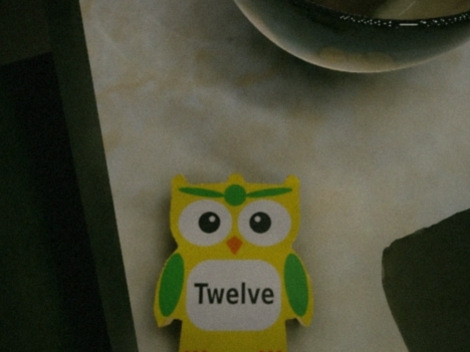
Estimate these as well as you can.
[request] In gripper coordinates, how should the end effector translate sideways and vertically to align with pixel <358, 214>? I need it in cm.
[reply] 4.7 right / 1.7 down
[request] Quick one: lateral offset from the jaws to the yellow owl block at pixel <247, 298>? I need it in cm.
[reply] 0.2 right
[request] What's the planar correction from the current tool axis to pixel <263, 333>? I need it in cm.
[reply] 0.7 right / 4.0 down
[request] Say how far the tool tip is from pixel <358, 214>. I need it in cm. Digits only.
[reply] 7.0
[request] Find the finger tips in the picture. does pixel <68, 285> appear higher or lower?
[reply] lower
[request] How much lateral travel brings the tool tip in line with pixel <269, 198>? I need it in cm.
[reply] 1.0 right
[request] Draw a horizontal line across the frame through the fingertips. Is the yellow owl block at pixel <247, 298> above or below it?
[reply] below
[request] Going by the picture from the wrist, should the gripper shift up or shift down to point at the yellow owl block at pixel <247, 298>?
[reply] down
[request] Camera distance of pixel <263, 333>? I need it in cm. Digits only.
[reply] 14.5
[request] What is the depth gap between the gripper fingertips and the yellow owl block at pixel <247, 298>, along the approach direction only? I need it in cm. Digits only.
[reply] 1.2
